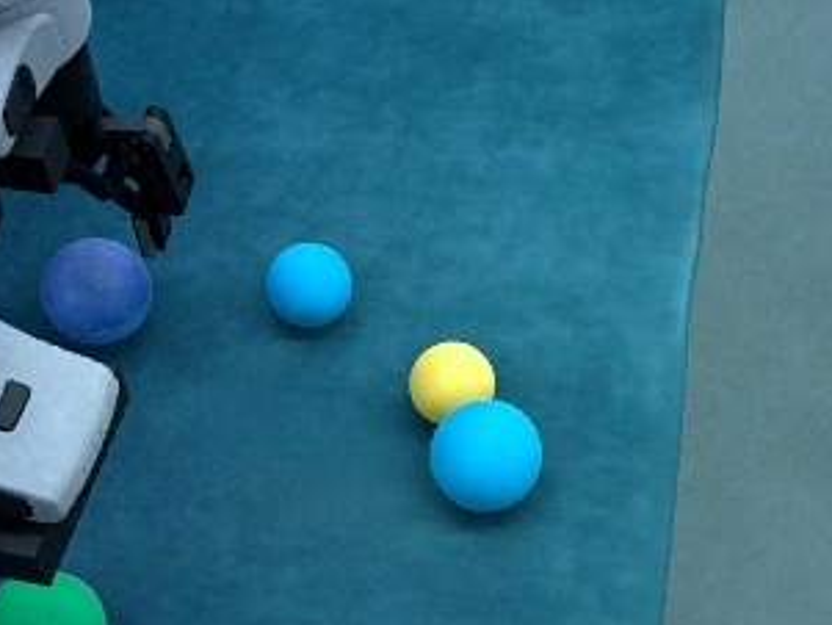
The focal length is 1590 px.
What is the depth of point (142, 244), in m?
0.87
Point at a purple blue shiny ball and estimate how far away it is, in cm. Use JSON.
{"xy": [103, 300], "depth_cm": 91.8}
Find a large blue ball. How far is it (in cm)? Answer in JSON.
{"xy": [485, 463], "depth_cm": 87.0}
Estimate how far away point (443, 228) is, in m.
1.03
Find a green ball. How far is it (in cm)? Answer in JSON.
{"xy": [31, 618], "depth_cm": 79.7}
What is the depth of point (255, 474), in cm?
92.0
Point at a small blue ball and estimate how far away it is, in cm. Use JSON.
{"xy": [322, 275], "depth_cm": 94.3}
